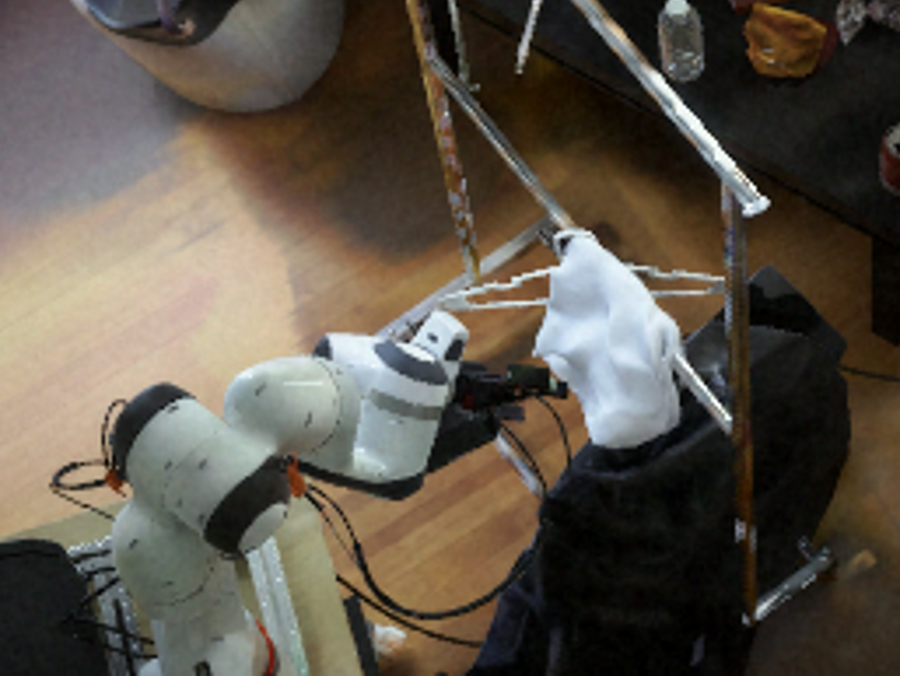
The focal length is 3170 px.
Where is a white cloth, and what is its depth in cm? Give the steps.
Position in the image: (597, 327)
Endpoints: (557, 270), (666, 430)
Size in the image = sqrt((666 - 557)^2 + (430 - 270)^2) = 194 px
True size: about 25.4 cm
Depth = focal length * true size / size in the image = 3170 * 25.4 / 194 = 415.0 cm
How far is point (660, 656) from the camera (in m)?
4.658
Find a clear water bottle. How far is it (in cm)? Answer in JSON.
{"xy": [681, 36], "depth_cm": 457.1}
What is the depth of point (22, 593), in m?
3.979
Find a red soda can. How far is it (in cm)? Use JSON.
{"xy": [898, 176], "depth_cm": 454.1}
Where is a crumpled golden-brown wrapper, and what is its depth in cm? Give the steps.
Position in the image: (800, 43)
Endpoints: (746, 35), (819, 53)
Size in the image = sqrt((819 - 746)^2 + (53 - 35)^2) = 75 px
True size: about 11.1 cm
Depth = focal length * true size / size in the image = 3170 * 11.1 / 75 = 469.2 cm
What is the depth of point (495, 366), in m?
5.011
